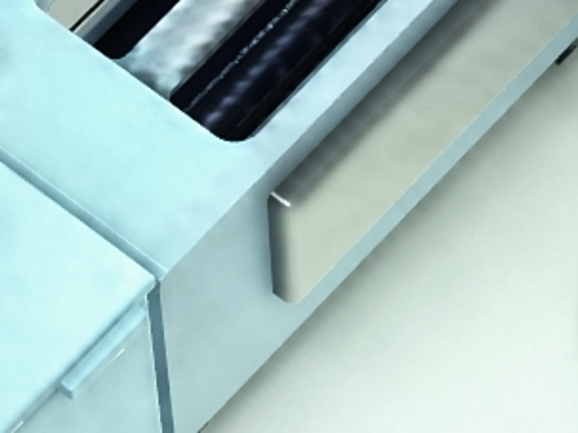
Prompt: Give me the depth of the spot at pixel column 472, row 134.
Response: 2.37 m

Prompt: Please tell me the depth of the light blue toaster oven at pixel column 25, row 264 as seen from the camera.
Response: 2.16 m

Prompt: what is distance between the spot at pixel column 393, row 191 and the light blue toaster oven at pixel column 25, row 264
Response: 0.21 m

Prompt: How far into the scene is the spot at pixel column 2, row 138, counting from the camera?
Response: 2.20 m

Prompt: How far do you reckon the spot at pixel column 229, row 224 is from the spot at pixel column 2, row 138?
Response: 0.11 m

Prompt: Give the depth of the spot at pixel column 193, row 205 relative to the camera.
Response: 2.18 m

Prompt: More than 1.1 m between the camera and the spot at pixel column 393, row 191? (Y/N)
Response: Y

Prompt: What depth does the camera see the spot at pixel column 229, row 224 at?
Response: 2.19 m

